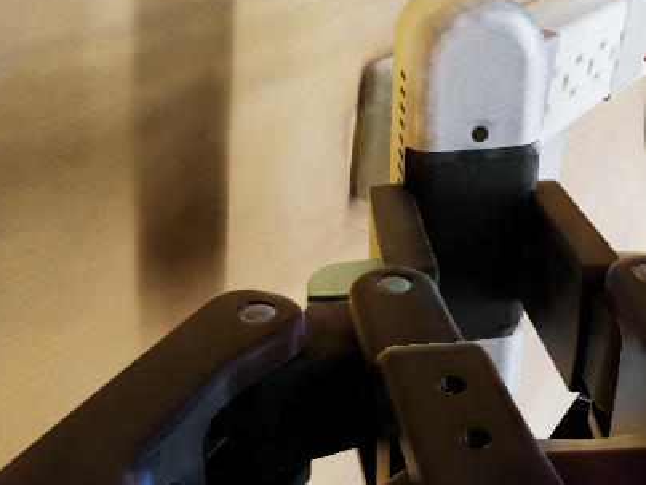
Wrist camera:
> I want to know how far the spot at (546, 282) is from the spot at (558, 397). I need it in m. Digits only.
0.529
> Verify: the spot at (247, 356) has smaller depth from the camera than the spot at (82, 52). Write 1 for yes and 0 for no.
1
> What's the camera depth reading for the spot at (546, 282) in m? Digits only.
0.147
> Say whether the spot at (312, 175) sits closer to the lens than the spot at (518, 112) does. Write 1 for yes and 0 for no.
0
